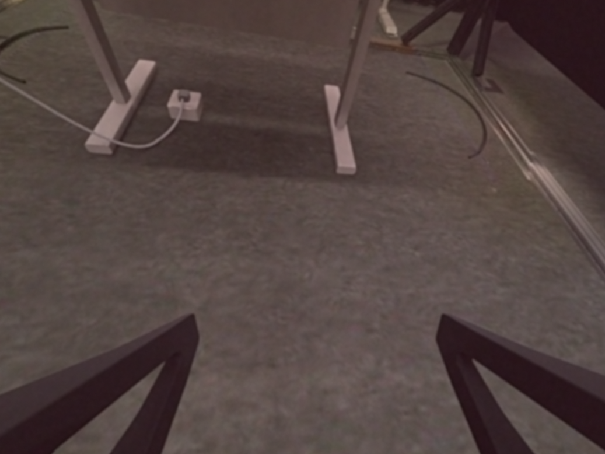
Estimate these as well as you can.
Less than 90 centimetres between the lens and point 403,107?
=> No
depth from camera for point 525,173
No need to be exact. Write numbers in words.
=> One hundred one centimetres
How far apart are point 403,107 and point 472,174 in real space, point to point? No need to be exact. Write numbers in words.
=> Forty-three centimetres
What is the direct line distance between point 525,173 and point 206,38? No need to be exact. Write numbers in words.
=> One hundred forty-nine centimetres
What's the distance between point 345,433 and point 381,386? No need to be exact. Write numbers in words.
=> Eleven centimetres
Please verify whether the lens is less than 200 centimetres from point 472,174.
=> Yes
